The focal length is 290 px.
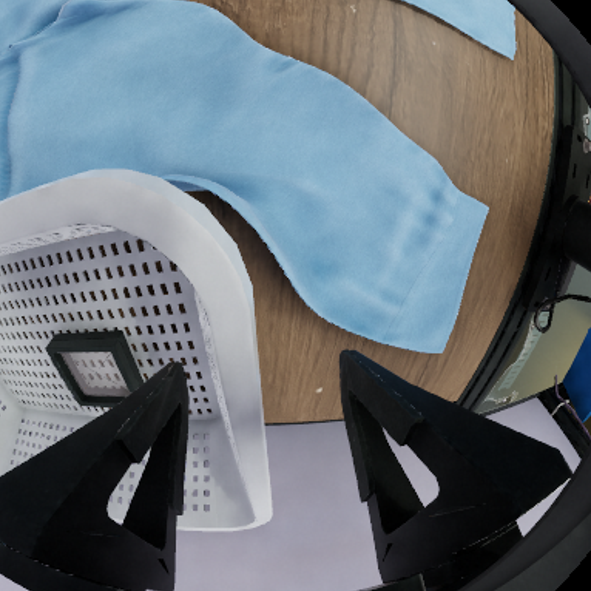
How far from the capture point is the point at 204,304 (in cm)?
7.2

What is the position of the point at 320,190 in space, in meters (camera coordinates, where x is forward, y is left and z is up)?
(0.158, -0.015, 0.061)

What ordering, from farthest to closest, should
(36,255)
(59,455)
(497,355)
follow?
(497,355) → (36,255) → (59,455)

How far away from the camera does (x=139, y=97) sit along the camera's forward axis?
0.12 m

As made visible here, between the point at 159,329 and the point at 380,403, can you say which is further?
the point at 159,329

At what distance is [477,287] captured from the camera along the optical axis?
228 millimetres

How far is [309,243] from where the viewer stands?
176 millimetres

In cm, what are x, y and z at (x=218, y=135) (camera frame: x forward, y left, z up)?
(13.6, 4.0, 8.9)

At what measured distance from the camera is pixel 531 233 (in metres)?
0.21

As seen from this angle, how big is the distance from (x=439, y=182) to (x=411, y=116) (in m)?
0.05

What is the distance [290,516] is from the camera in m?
0.24

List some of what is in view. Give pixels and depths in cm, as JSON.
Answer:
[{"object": "white plastic basket", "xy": [136, 210], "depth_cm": 5.7}, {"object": "small black box", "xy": [96, 363], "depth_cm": 18.3}]

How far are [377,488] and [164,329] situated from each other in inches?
7.05

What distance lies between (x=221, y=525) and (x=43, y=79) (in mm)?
348

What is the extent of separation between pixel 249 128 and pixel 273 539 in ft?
1.12

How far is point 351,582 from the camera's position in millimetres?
172

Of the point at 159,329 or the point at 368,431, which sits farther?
the point at 159,329

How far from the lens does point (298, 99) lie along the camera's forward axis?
0.437ft
